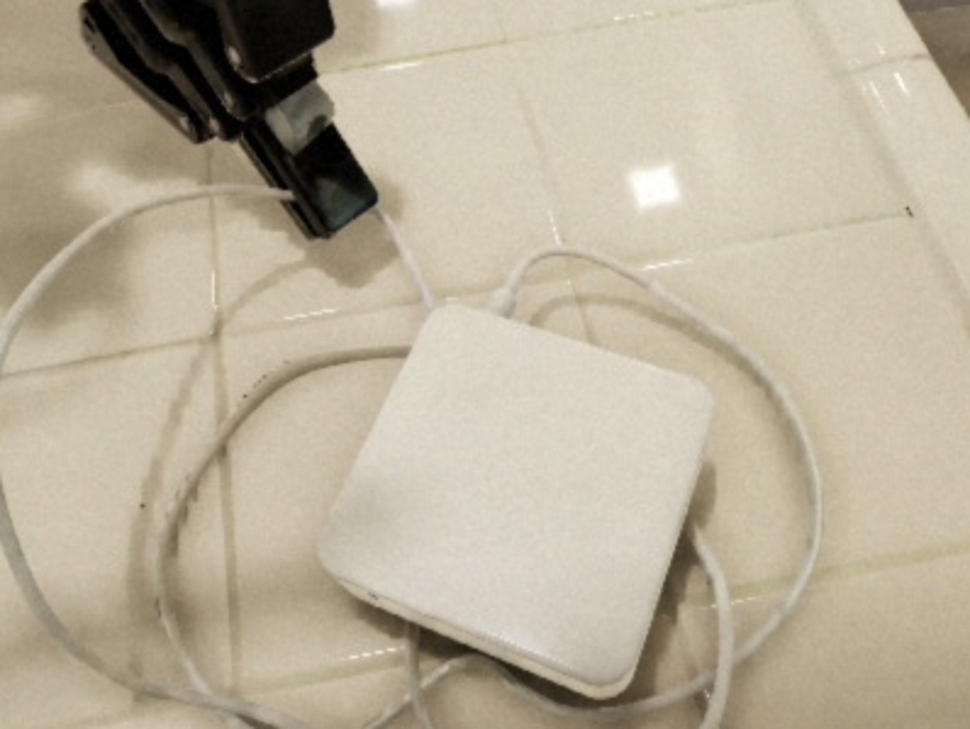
The white power adapter at (520, 427) sits 8.8 inches from the camera.
The width of the white power adapter at (520, 427) is 3.1 inches.
